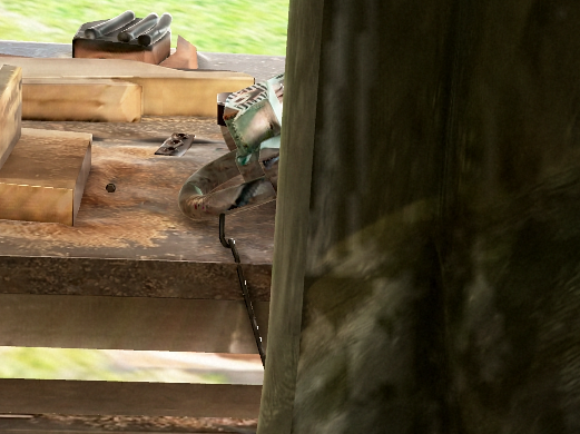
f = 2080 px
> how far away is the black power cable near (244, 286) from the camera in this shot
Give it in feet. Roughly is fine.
8 ft
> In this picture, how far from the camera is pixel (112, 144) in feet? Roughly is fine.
9 ft
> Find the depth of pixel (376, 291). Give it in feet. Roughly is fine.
4 ft
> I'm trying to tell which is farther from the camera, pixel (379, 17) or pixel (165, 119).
pixel (165, 119)
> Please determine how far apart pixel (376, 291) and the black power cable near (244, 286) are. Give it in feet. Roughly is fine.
4 ft
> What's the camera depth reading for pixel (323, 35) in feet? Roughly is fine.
4 ft
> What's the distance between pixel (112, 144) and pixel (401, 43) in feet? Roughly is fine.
5 ft
